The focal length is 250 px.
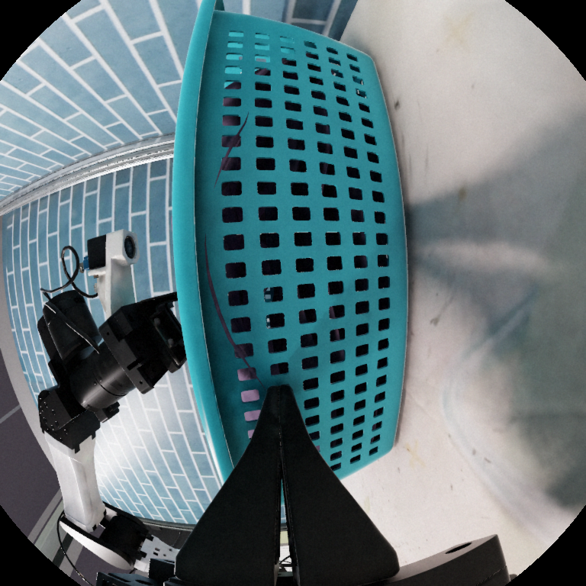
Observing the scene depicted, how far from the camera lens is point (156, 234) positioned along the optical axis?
39.7 centimetres

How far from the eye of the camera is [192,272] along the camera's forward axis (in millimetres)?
74

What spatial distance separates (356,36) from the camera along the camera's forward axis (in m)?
0.115

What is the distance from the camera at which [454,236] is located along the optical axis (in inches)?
3.41

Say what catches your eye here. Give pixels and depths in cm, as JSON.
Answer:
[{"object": "turquoise plastic basket", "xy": [213, 361], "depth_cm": 9.1}, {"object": "purple cloth", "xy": [251, 372], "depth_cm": 9.7}]

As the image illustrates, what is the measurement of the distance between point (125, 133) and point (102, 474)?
0.879 metres

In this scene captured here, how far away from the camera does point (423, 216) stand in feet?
0.349

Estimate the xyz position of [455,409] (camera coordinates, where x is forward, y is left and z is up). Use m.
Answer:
(0.087, -0.073, -0.052)

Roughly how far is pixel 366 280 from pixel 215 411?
0.086m

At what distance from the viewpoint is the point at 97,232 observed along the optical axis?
0.378m

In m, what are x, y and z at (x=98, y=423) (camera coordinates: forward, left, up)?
(0.220, 0.250, -0.168)

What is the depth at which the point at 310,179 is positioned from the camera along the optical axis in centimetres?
9.6

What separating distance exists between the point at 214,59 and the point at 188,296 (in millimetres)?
109

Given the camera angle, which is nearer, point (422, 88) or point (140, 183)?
point (422, 88)

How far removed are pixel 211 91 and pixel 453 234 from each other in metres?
0.119

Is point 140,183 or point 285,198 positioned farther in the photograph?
point 140,183

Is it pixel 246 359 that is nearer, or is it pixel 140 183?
pixel 246 359

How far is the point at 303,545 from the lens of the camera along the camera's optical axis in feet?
0.098
